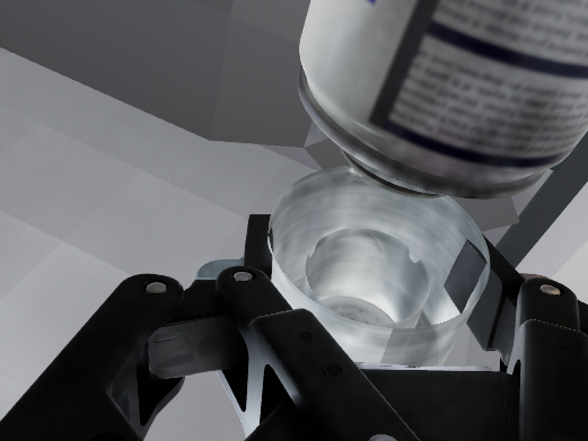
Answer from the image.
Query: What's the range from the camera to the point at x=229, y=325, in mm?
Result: 117 mm
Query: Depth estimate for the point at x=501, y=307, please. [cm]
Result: 13.4 cm
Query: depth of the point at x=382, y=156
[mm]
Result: 95 mm
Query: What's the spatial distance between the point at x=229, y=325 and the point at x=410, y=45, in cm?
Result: 7.0 cm
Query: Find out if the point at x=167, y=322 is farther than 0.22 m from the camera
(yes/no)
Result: no
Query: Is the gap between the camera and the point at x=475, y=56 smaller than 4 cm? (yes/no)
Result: no
